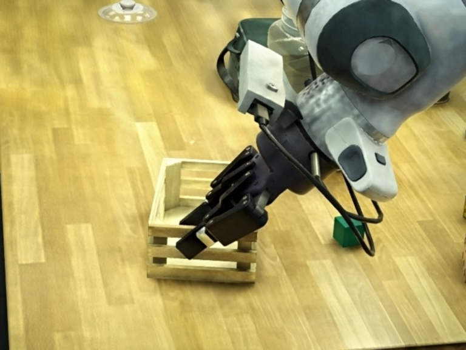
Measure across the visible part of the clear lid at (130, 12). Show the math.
True size ≈ 9.6 cm
Opposite edges: (97, 12), (157, 12)
Size in the image = 157 − 97 = 60 px
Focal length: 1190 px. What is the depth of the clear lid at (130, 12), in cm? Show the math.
Distance = focal length × true size ÷ size in the image = 1190 × 9.6 ÷ 60 = 190.4 cm
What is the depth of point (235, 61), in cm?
166.3
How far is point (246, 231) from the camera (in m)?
1.112
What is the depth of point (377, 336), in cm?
113.6
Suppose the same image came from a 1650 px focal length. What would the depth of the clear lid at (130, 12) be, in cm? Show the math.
Distance = focal length × true size ÷ size in the image = 1650 × 9.6 ÷ 60 = 264.0 cm
